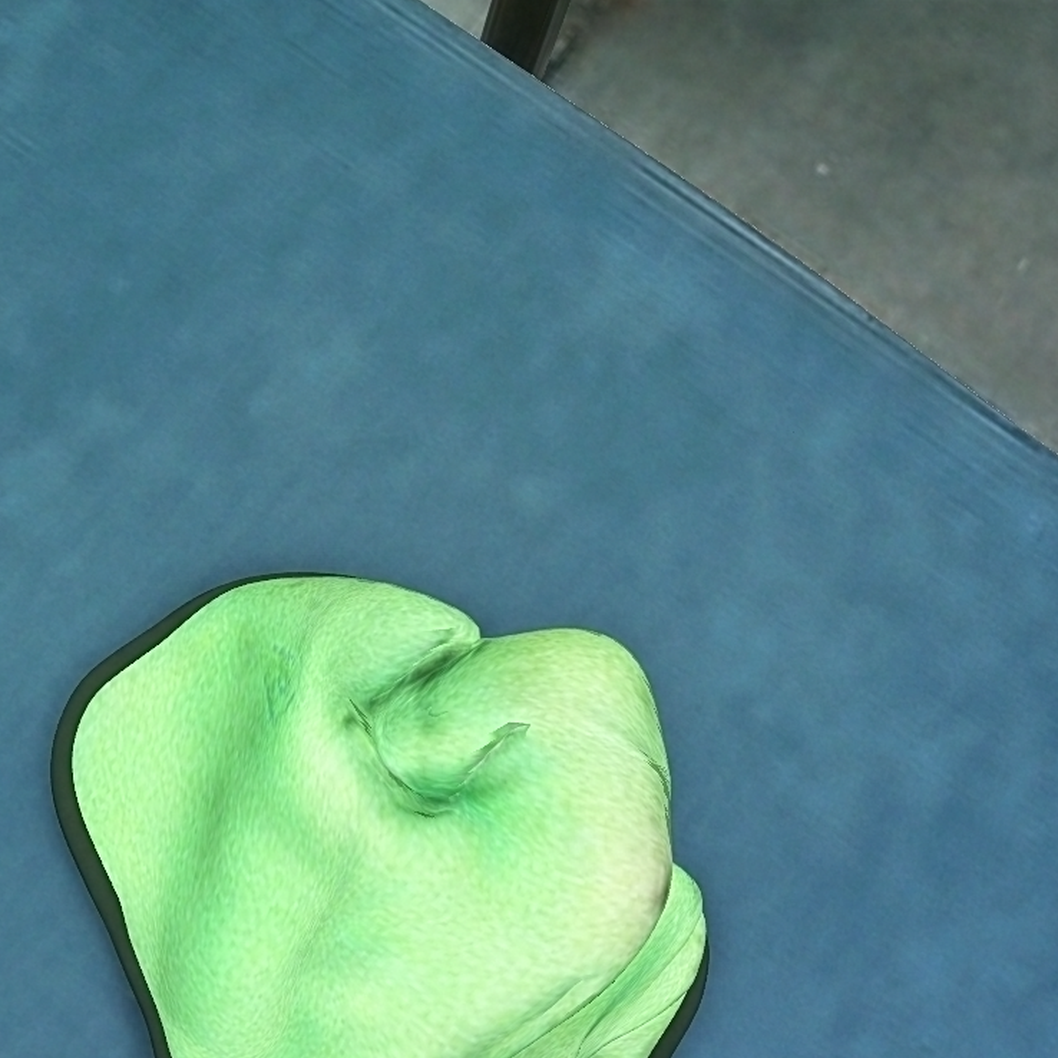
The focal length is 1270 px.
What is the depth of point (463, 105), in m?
0.457
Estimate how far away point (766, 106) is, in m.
1.378
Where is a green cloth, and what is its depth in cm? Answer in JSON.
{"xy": [316, 869], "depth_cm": 32.9}
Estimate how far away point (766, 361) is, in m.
0.451
